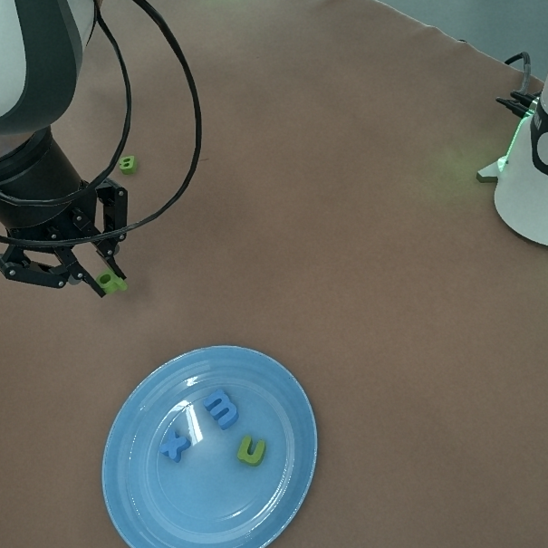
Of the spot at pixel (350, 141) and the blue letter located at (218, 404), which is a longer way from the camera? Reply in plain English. The spot at pixel (350, 141), I'd say.
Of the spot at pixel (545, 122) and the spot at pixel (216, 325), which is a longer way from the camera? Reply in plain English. The spot at pixel (216, 325), I'd say.
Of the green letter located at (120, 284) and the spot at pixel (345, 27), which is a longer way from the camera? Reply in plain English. The spot at pixel (345, 27), I'd say.
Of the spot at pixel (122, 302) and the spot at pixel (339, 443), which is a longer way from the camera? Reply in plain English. The spot at pixel (122, 302), I'd say.
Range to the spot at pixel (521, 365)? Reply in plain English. The camera is 455mm from the spot at pixel (521, 365).
